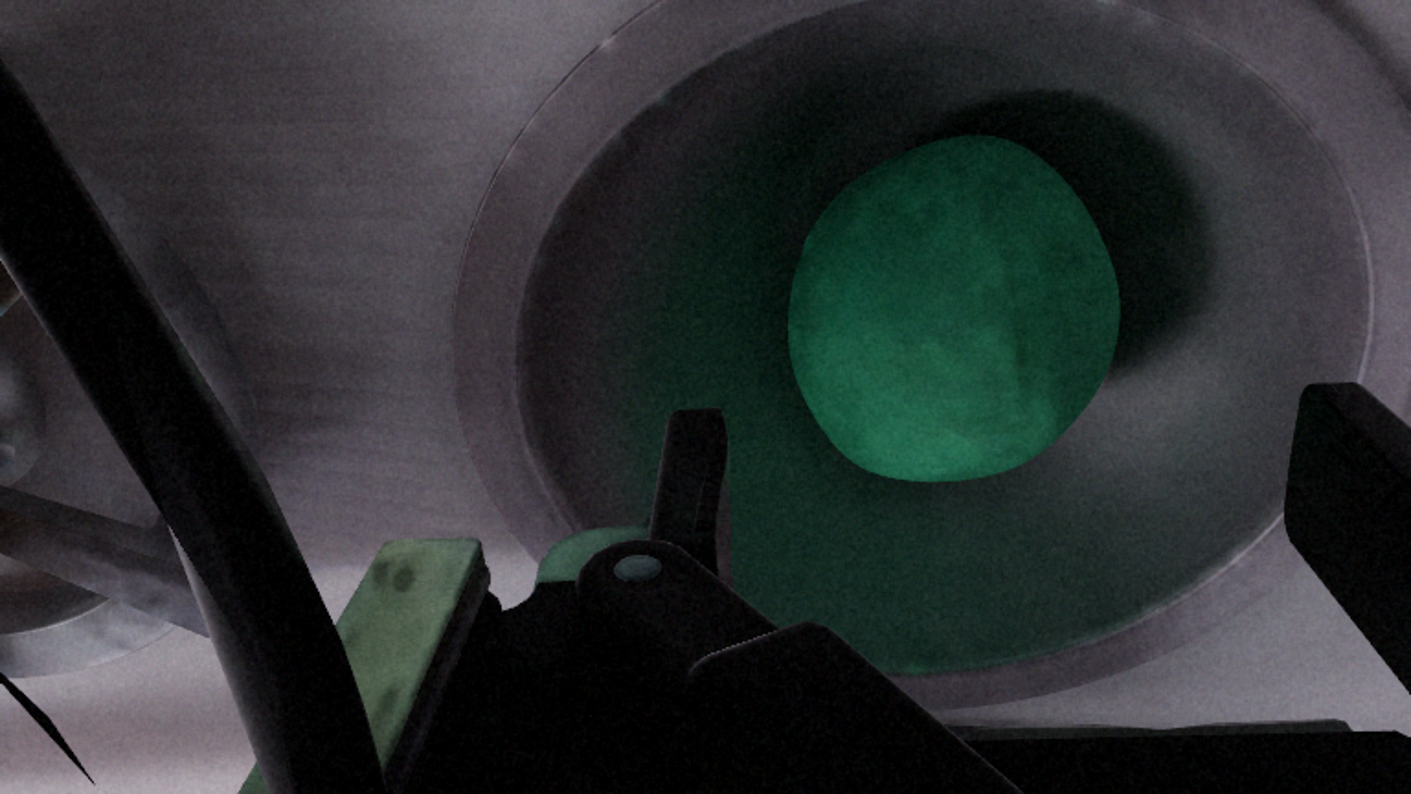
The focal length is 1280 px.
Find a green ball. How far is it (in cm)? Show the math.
Pixel: (967, 302)
Endpoints: (799, 389), (1102, 238)
Size in the image = sqrt((1102 - 799)**2 + (389 - 238)**2) = 339 px
Actual size ~ 6.2 cm
Depth = focal length * actual size / size in the image = 1280 * 6.2 / 339 = 23.4 cm
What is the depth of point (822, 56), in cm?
24.5
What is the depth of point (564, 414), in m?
0.25
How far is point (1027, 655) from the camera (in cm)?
25.9
